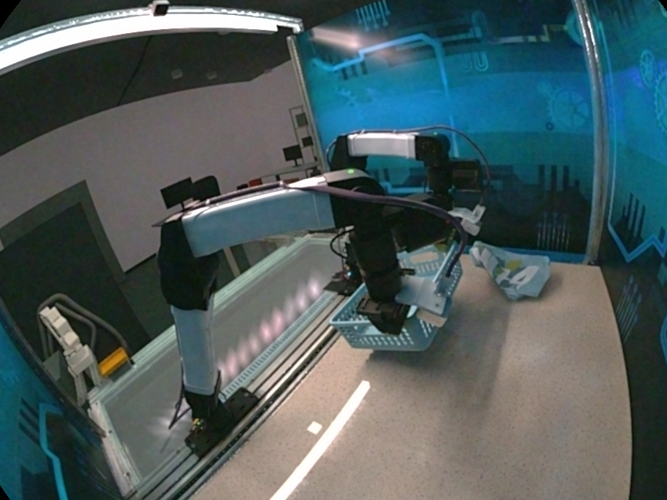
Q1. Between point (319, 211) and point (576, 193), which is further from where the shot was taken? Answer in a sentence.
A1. It's point (576, 193).

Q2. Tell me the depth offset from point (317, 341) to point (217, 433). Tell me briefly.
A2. Estimated -9.1 inches.

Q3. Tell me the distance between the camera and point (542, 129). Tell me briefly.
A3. Estimated at 25.2 inches.

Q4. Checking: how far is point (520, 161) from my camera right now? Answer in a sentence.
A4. It's 28.8 inches away.

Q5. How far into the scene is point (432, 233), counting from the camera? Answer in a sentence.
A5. The depth is 13.8 inches.

